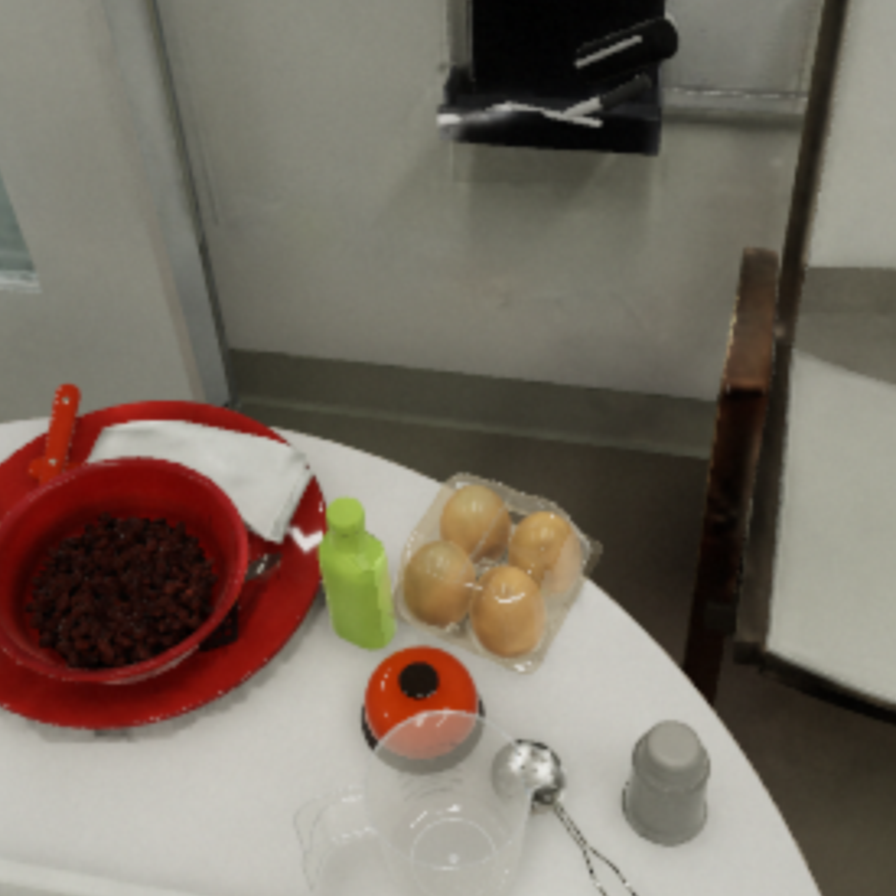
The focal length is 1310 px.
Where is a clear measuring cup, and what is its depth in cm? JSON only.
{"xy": [438, 812], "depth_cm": 72.4}
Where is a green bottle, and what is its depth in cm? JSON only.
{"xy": [363, 588], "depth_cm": 75.4}
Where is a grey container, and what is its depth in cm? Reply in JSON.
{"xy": [666, 809], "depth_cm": 67.7}
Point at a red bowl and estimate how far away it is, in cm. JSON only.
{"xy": [70, 500], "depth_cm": 84.6}
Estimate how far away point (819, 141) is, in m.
1.296
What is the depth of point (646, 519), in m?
1.753
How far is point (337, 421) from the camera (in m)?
1.933
